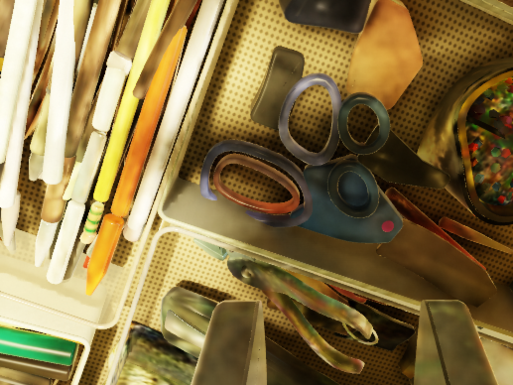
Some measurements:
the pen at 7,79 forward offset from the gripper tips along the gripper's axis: 178 mm.
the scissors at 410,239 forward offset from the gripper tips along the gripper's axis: 212 mm.
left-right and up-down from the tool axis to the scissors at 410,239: Right by 48 mm / down by 98 mm.
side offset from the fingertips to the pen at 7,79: Left by 139 mm.
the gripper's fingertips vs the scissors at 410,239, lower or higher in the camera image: Lower.
